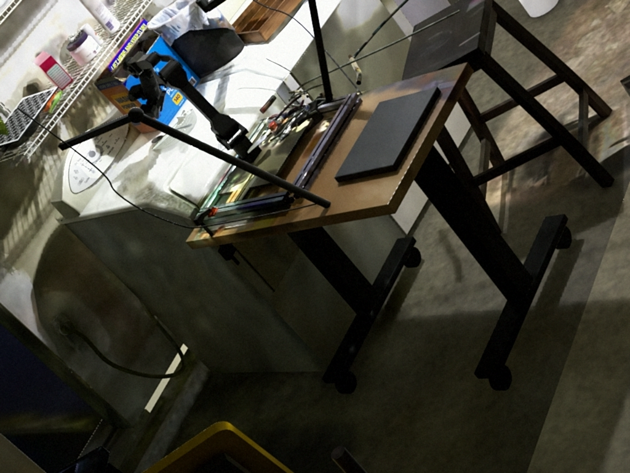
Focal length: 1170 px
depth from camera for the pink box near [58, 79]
approximately 442cm
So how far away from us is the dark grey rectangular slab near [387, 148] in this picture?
approximately 341cm
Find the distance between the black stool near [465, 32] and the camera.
approximately 395cm
